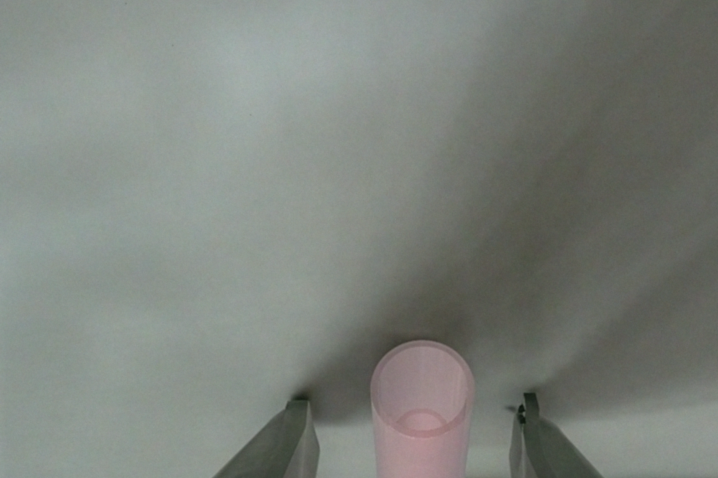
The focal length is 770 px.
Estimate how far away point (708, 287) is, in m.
0.088
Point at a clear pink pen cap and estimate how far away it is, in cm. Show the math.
Location: (416, 373)
Edges: (373, 429), (470, 429)
Size in pixels = 470 − 373 = 97 px
Real size ≈ 1.2 cm
Distance = focal length × real size / size in pixels = 770 × 1.2 / 97 = 9.5 cm
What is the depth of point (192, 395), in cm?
11.1
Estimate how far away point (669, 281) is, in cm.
8.7
